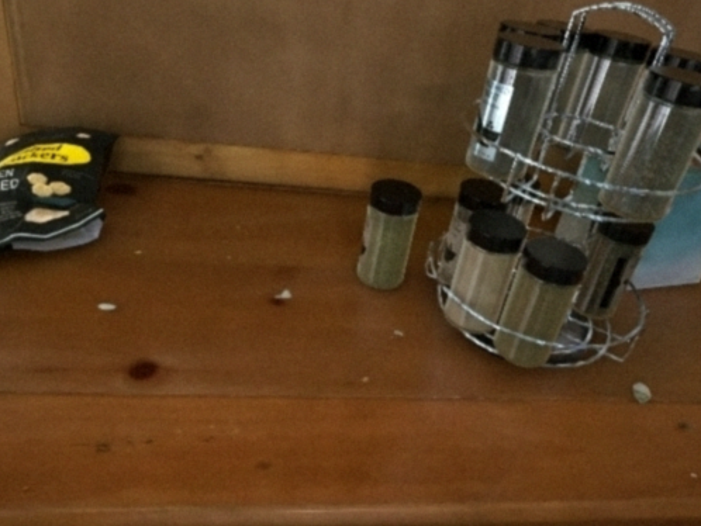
1. Could you estimate how far the spice bottle @ x=383, y=242 is from the camera? Measure in m.
0.484 m.
2. From the camera's viewpoint, is the metal holder @ x=658, y=16 closer in than point x=31, y=262?
Yes.
3. Give me the depth of the black snack bag @ x=19, y=184. Measure in m.
0.502 m.
4. When you look at this picture and think about how far things are from the camera, which would you say is nearer, point x=207, y=71 or point x=694, y=100?
Point x=694, y=100.
